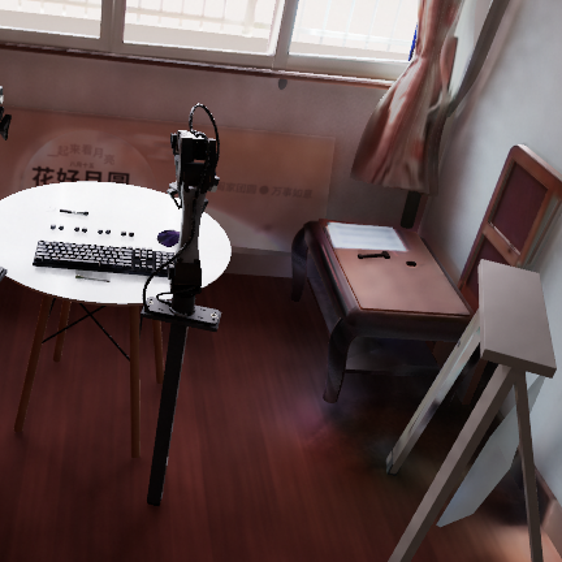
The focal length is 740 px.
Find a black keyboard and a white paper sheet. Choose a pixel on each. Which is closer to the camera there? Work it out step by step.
Black keyboard: pixel (93, 258), depth ≈ 219.2 cm
White paper sheet: pixel (342, 237), depth ≈ 321.4 cm
Comparison: 219.2 < 321.4
Answer: black keyboard
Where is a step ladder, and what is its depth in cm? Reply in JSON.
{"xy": [517, 315], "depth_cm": 185.7}
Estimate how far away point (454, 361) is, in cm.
227.1
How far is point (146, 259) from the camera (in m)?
2.23
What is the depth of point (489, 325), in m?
1.80
